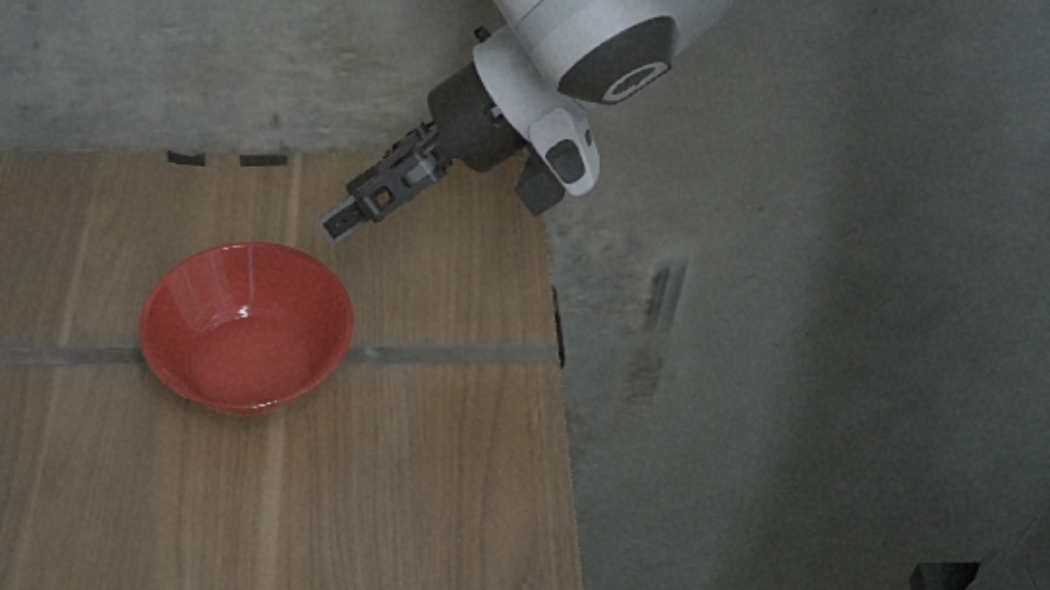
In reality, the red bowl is 16.0cm wide.
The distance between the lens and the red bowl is 113.0cm.
